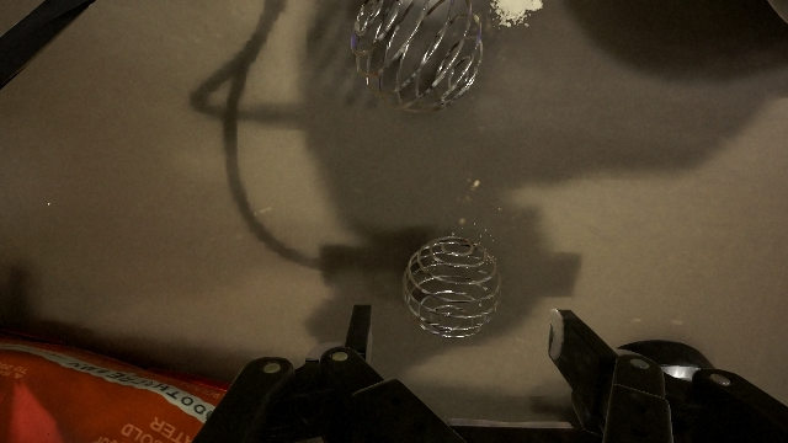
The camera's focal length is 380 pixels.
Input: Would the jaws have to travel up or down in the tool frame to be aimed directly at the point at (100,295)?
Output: down
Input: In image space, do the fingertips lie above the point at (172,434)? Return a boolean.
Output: true
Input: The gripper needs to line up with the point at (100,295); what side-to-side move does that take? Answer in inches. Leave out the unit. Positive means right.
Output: -9.0
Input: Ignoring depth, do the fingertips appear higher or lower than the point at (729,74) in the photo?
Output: lower
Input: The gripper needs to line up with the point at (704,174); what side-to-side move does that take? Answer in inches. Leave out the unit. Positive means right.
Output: 5.5
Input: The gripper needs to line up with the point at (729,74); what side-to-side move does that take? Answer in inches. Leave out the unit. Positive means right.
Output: 5.2
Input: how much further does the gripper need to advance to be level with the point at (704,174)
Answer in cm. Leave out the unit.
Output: 5.1
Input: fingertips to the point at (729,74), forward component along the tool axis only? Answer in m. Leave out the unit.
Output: 0.040
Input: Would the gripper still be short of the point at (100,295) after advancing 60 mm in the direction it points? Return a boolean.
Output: true
